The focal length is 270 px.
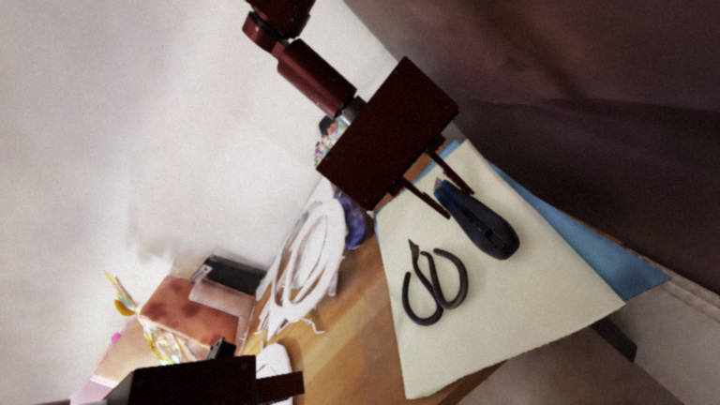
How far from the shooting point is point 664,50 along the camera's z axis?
0.200 meters

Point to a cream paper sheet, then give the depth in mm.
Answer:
(547, 268), 249 mm

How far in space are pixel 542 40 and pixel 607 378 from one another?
88.6 cm

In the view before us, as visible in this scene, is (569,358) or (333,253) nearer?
(333,253)

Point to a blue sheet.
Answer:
(624, 282)

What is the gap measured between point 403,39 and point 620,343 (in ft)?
2.711

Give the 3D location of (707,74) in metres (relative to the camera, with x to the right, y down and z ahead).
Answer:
(0.249, -0.092, 0.193)

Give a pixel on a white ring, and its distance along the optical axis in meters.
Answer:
(298, 309), 0.523 meters

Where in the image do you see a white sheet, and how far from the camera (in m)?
(275,323), 0.607 m

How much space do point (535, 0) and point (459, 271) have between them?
0.274 m

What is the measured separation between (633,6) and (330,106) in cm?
25.7

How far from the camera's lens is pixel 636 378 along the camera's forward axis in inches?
26.26

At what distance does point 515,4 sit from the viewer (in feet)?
0.860

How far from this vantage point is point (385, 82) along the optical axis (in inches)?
11.70

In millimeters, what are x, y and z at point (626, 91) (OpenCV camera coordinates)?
(252, -105, 254)

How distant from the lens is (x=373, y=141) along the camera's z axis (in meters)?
0.313

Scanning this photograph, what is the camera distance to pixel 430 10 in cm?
37.6

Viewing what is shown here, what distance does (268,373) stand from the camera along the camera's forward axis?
525mm

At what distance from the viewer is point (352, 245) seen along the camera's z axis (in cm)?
51.1

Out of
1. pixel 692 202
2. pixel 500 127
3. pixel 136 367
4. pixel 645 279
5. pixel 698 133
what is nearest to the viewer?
pixel 645 279

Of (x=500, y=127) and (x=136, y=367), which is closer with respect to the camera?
(x=500, y=127)
